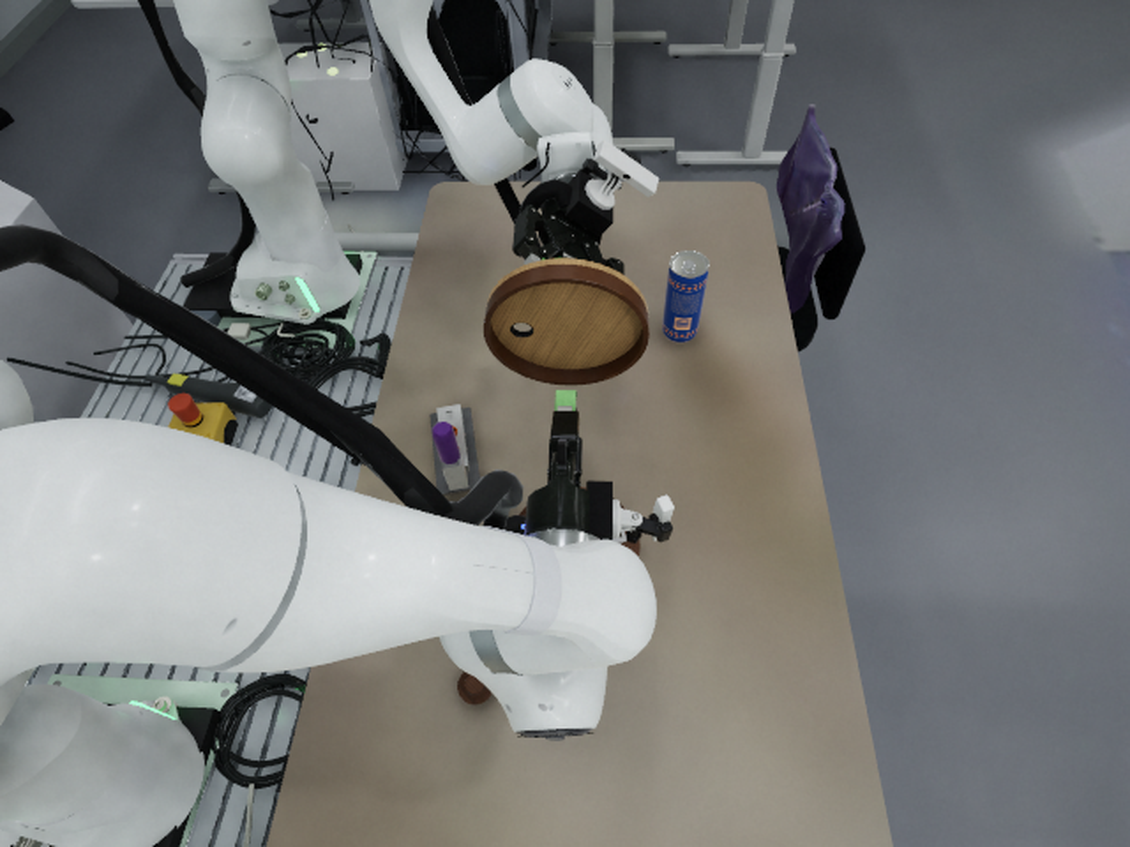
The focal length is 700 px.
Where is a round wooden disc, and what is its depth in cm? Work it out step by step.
Position in the image: (581, 306)
Opposite edges: (483, 321), (647, 321)
Apparent size = 647 − 483 = 164 px
Actual size ≈ 17.0 cm
Distance from the camera = focal length × actual size / apparent size = 700 × 17.0 / 164 = 72.6 cm
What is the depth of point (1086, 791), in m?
1.438
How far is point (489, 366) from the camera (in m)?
1.014
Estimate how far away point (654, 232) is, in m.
1.171
